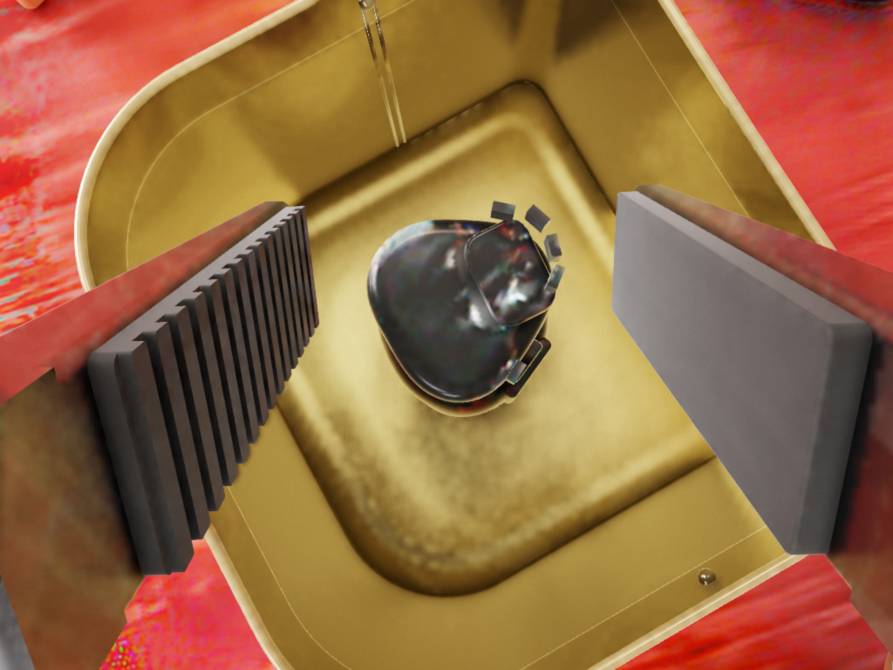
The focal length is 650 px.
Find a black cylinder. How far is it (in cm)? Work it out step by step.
Position in the image: (453, 345)
Edges: (380, 337), (557, 287)
Apparent span = √((557 - 380)² + (337 - 287)²) = 184 px
Real span ≈ 3.8 cm
Distance from the camera = focal length · real span / apparent span = 650 · 3.8 / 184 = 13.4 cm
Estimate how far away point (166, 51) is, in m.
0.229
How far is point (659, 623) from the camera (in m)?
0.118
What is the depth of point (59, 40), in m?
0.231
